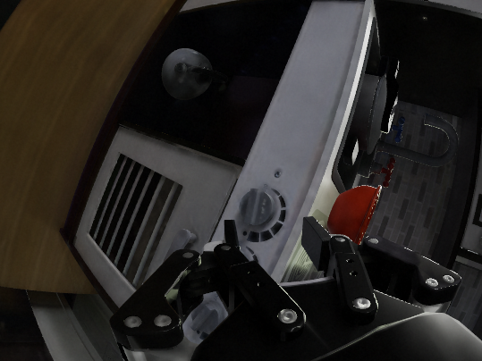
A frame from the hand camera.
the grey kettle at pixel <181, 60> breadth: 11.7 centimetres.
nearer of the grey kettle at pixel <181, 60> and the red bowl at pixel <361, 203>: The red bowl.
